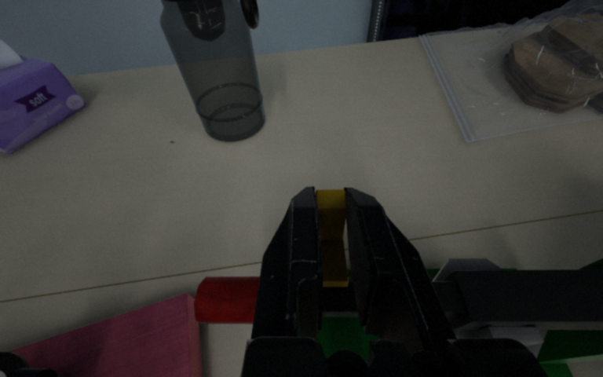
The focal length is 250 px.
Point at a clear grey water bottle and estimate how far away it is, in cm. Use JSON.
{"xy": [224, 39], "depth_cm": 22.5}
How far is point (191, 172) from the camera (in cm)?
28.3
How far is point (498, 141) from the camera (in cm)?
29.3
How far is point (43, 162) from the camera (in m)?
0.304
